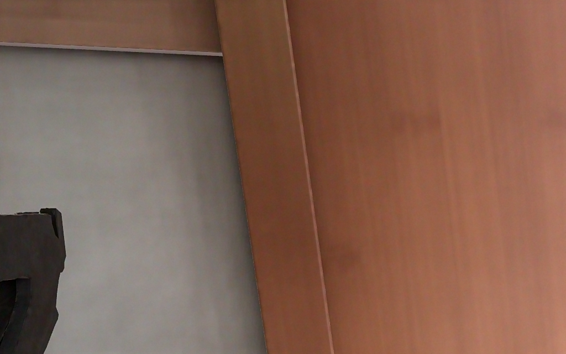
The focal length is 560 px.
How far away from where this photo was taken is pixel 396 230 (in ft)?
0.484

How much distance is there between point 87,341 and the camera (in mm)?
168

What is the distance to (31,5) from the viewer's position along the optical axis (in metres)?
0.148

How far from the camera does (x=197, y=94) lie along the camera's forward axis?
160 millimetres

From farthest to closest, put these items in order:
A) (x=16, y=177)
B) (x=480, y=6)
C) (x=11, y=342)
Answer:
(x=16, y=177)
(x=480, y=6)
(x=11, y=342)

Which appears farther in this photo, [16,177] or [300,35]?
[16,177]

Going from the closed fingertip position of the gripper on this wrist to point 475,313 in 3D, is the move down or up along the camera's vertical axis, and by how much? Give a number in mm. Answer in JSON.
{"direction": "down", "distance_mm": 25}

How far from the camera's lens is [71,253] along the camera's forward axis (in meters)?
0.165

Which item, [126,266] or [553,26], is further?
[126,266]

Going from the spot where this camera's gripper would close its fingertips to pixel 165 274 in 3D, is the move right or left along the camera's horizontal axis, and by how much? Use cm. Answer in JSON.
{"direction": "left", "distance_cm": 4.2}

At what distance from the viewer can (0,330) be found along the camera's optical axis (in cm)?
8.1

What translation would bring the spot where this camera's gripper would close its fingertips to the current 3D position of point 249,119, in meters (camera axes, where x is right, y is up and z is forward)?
(-0.016, 0.026, 0.044)

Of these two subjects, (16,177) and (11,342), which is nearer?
(11,342)

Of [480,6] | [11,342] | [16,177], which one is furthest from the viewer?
[16,177]

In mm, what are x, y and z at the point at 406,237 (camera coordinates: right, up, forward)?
(33, -16, 148)

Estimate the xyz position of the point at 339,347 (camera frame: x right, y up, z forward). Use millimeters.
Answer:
(15, -46, 151)

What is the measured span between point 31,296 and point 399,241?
93 mm

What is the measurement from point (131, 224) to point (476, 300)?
0.099 m

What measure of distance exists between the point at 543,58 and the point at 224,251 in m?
0.101

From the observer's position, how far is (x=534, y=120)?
144 mm

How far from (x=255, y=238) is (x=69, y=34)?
7.3cm

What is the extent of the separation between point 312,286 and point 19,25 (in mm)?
103

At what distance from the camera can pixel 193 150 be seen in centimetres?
16.2

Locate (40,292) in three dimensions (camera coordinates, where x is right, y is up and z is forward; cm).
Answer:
(-3.8, -1.8, 8.8)

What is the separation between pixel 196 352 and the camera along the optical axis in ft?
0.551

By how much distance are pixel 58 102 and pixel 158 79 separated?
1.15 inches

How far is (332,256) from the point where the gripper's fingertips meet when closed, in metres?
0.053
